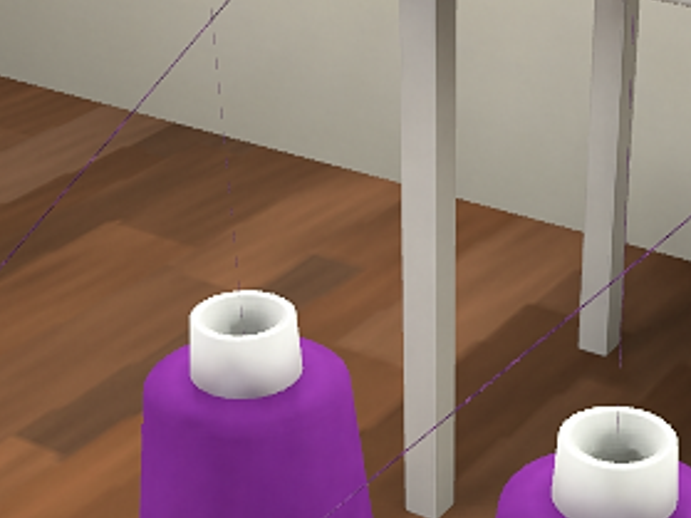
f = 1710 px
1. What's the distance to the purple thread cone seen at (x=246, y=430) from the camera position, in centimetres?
Around 38.0 cm.
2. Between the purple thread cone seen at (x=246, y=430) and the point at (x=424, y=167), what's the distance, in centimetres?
Around 144.0 cm.
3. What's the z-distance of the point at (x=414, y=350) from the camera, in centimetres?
Around 192.4 cm.
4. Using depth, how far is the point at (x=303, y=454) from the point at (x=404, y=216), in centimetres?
Around 147.4 cm.
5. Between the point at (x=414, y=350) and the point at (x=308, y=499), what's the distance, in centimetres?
Around 153.9 cm.
